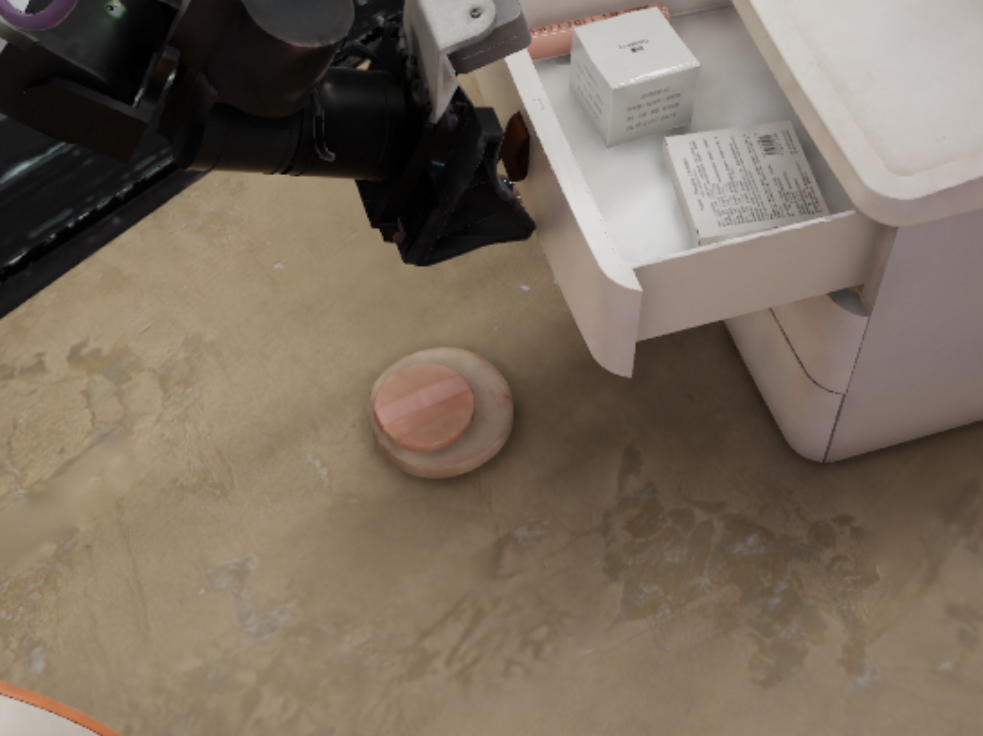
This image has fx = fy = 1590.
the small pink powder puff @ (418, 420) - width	61 millimeters
